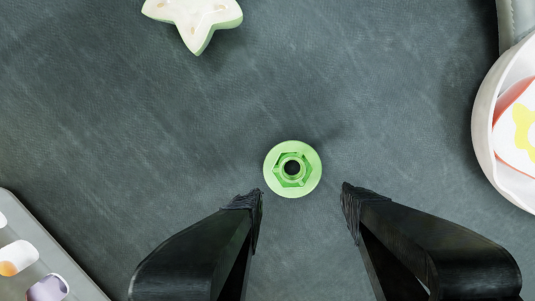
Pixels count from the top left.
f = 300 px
1. What horizontal-and-vertical displacement aligns the gripper with the surface at (155,78)? A rough figure will do. Don't use digits.
three inches to the left, two inches up
2. I need to point straight at the surface at (313,233). How much left/right, how much up/down? A rough figure will do. Don't use digits.
zero inches to the right, two inches down
3. Tool tip moves 0.6 inches along its heading. Still short of the surface at (464,214) afterwards?
yes
4. How far does the surface at (464,214) sit to either side of the jaws? A rough figure will do. Don't use digits.
four inches to the right
5. In the direction the gripper is pointing, how far off is the surface at (313,233)? A rough figure will do. Don't use digits.
one inch
6. What's the approach distance from the fingertips to the surface at (155,78)? A rough figure will do. Don't use digits.
two inches
